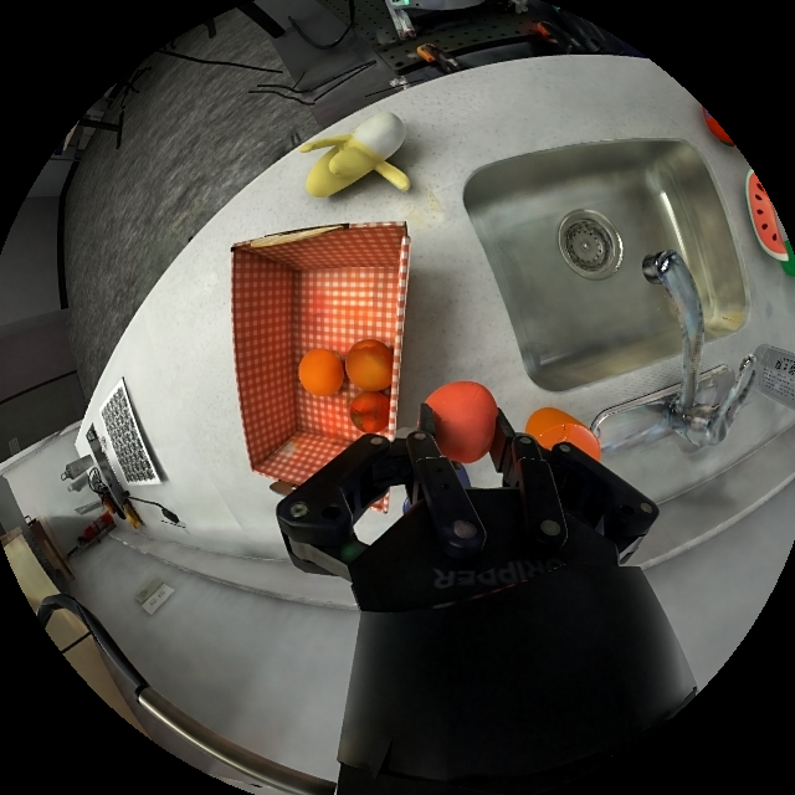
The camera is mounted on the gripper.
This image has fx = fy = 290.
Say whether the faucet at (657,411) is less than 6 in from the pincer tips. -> no
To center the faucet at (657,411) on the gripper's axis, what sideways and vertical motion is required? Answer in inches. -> right 10.2 in / down 1.3 in
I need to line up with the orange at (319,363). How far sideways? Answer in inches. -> left 5.1 in
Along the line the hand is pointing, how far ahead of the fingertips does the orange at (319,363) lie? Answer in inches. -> approx. 5.6 in
